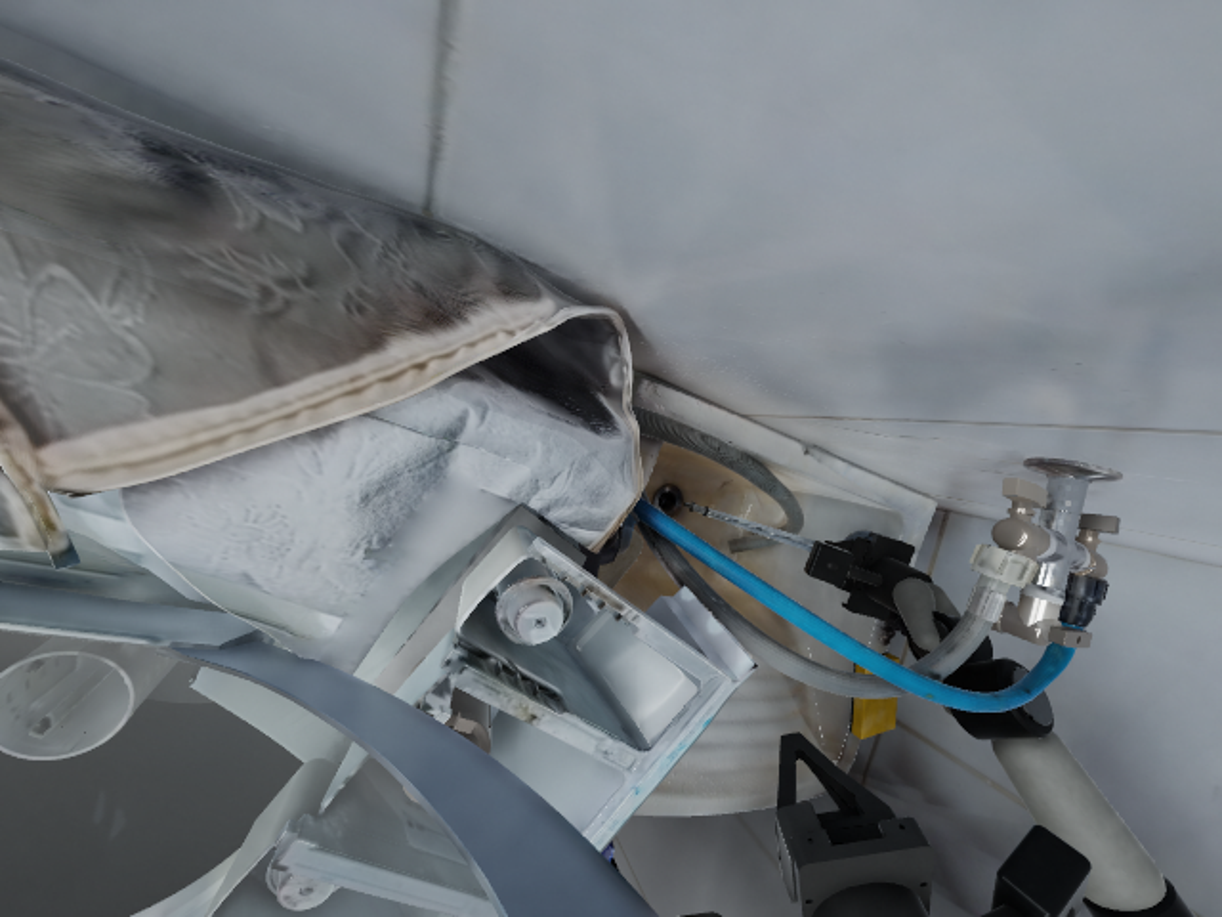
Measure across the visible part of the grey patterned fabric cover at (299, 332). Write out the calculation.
Real span ≈ 20.1 cm
Opposite edges: (202, 594), (352, 191)
Apparent span = √((352 - 202)² + (594 - 191)²) = 430 px
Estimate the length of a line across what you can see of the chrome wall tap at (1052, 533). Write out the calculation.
Real span ≈ 13.6 cm
Opposite edges: (1034, 643), (1065, 458)
Apparent span = √((1065 - 1034)² + (643 - 458)²) = 188 px
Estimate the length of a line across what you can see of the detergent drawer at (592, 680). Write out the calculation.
Real span ≈ 14.4 cm
Opposite edges: (464, 583), (687, 752)
Apparent span = √((687 - 464)² + (752 - 583)²) = 280 px
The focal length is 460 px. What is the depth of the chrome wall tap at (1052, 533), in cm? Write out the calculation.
Depth = focal length × real span / apparent span = 460 × 13.6 / 188 = 33.3 cm
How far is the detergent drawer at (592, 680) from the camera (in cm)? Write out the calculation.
Depth = focal length × real span / apparent span = 460 × 14.4 / 280 = 23.7 cm
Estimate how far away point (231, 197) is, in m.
0.193
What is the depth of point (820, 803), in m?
0.824
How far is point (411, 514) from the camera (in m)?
0.215
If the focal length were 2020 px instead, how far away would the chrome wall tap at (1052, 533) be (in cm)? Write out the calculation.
Depth = focal length × real span / apparent span = 2020 × 13.6 / 188 = 146.1 cm
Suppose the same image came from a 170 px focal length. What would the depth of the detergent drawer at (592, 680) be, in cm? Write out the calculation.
Depth = focal length × real span / apparent span = 170 × 14.4 / 280 = 8.7 cm
